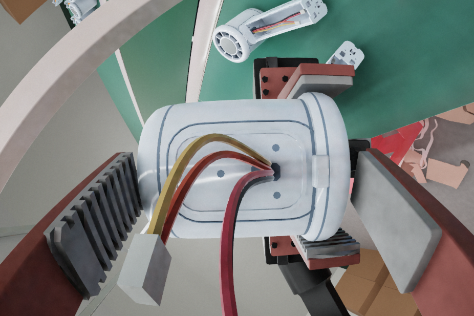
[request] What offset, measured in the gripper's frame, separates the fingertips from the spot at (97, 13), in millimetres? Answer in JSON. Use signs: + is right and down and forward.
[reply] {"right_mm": -140, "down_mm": -95, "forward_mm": 157}
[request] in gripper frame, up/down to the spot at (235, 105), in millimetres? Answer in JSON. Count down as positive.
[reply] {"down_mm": -20}
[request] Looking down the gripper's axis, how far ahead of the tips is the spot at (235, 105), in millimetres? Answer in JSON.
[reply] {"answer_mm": 12}
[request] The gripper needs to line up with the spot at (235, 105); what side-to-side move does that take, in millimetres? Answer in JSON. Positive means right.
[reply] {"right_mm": -3}
